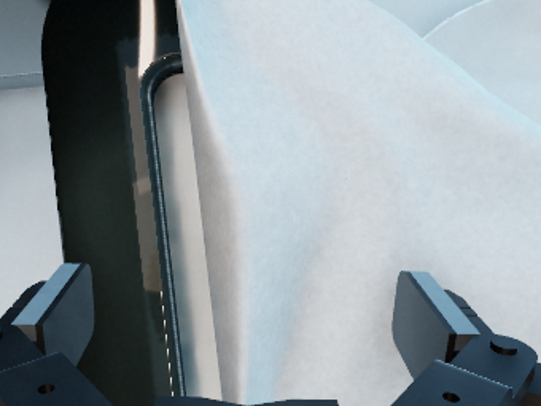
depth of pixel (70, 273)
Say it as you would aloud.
Thirteen centimetres.

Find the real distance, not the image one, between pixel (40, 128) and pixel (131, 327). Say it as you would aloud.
Twenty-four centimetres.

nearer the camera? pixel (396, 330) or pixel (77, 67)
Pixel (396, 330).

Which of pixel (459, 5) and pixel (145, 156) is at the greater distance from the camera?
Pixel (459, 5).

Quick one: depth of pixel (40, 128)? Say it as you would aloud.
Thirty-eight centimetres.

